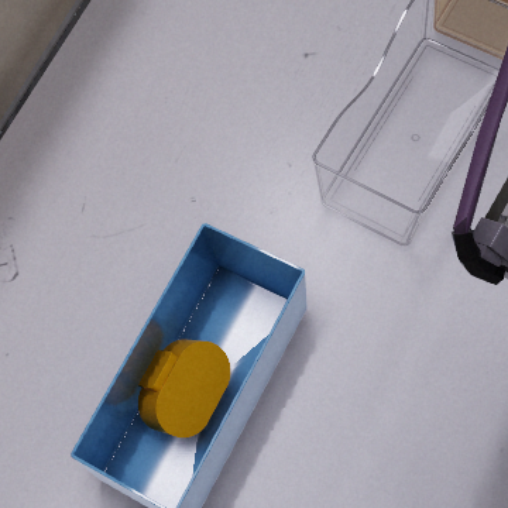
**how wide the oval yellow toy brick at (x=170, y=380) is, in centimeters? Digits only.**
5.0

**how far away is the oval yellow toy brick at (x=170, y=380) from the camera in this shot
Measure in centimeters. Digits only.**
61.5

